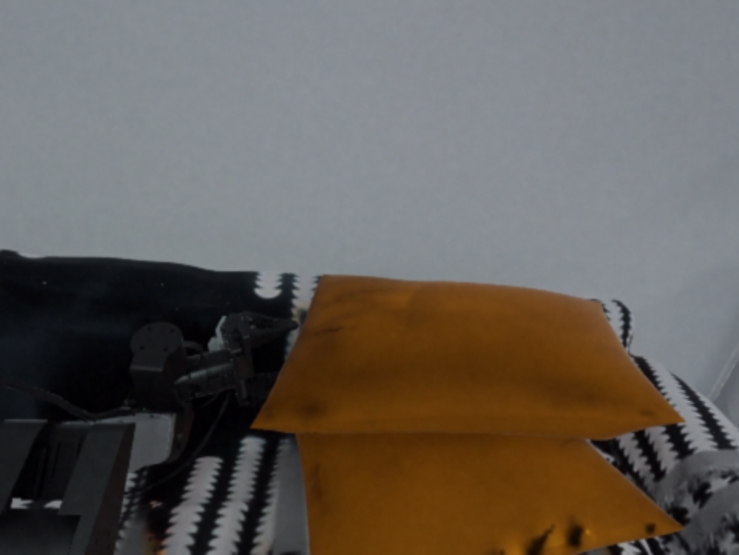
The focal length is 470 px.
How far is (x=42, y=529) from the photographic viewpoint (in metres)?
0.345

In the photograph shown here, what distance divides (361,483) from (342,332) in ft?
0.699

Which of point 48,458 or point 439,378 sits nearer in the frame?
point 48,458

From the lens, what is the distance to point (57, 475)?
39.8 cm

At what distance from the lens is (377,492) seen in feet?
2.117

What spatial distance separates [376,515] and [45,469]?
15.12 inches

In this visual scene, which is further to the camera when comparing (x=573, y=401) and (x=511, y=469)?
(x=511, y=469)

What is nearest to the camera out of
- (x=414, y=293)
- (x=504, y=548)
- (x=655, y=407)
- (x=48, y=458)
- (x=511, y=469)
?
(x=48, y=458)

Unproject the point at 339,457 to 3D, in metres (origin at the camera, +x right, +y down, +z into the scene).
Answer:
(-0.044, 0.274, 0.720)

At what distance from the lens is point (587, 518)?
622 mm

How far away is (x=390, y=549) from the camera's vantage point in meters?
0.586

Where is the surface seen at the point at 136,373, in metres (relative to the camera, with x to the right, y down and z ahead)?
(-0.269, 0.113, 0.567)

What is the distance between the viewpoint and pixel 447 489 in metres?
0.636

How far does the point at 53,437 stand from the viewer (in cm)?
40.3

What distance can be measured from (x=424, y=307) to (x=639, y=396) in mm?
306

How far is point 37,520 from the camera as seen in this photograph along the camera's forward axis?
35.1 centimetres

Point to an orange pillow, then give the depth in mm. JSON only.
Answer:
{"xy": [454, 349], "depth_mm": 605}

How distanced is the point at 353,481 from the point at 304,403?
6.54 inches
